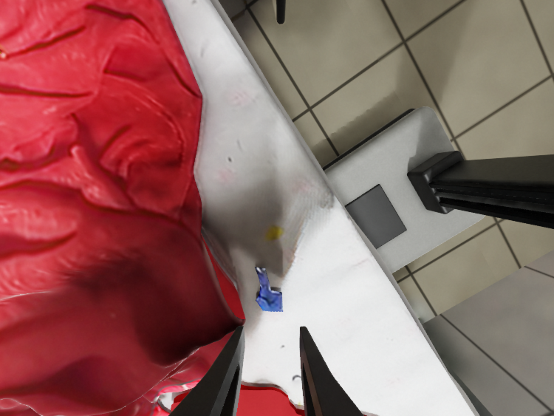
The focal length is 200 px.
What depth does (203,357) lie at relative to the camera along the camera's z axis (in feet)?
0.451

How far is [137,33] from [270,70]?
0.864m

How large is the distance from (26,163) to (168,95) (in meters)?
0.079

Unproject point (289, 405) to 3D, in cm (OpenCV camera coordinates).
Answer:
(1.0, 14.3, 14.8)

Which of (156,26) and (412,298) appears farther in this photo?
(412,298)

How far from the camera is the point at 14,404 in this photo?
3.63 inches

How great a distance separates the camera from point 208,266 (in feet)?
0.374

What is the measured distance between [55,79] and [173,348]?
146 mm

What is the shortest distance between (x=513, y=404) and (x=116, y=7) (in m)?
1.232

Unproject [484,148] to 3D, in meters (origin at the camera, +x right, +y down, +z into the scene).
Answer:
(0.902, -0.256, 0.868)

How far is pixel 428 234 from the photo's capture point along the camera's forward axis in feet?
2.381

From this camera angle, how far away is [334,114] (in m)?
0.849

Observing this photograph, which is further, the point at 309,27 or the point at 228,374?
the point at 309,27

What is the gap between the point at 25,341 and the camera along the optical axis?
0.094 meters

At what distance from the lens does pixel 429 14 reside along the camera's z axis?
78.3cm

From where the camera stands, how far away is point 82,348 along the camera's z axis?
9.6 cm
